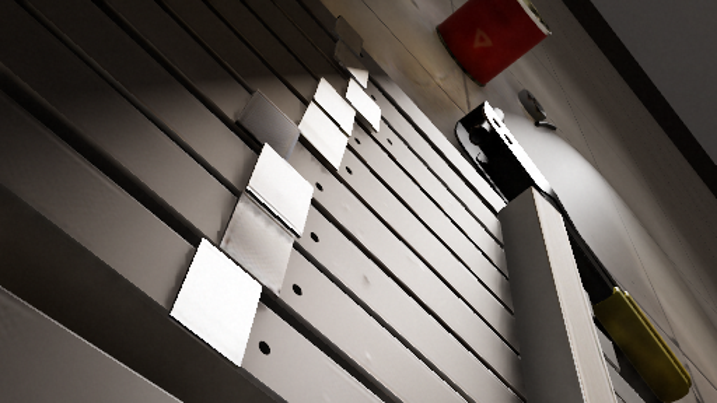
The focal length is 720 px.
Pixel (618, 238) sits 73.6 cm from the camera.
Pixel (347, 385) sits 17.4 cm from the camera.
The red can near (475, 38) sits 61.0 cm from the camera.
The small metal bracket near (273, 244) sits 18.1 cm from the camera.
